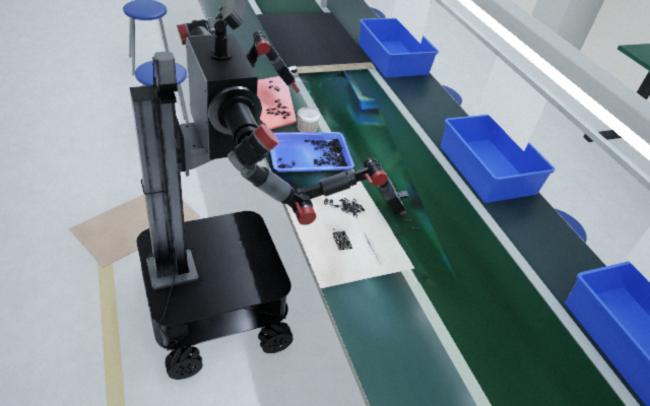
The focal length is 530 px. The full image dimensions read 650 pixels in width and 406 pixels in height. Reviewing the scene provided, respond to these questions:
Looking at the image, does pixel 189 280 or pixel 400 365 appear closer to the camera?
pixel 400 365

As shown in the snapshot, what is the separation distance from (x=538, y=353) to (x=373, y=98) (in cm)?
147.6

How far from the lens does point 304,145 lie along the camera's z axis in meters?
2.303

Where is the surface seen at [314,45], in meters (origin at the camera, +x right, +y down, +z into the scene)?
(-0.060, -0.889, 2.998)

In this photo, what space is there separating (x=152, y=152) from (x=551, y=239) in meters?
1.517

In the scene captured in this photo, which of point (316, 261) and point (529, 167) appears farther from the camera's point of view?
point (529, 167)

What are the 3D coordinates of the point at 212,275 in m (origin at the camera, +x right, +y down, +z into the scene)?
(-0.485, 0.314, 2.302)

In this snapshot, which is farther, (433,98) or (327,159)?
(433,98)

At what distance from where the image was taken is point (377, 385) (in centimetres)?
151.7

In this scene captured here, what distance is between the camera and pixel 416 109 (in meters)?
2.643

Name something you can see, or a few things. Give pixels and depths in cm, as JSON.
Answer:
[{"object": "blue plastic tray", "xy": [289, 149], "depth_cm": 226.9}]

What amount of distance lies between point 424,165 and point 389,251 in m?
0.563

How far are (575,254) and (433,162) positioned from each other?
0.682 metres

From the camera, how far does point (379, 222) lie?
2009 mm

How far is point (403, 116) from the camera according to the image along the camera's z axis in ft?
8.484

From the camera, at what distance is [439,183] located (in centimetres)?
223.9

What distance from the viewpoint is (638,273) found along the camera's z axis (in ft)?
6.080

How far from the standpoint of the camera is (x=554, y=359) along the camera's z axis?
1660 millimetres
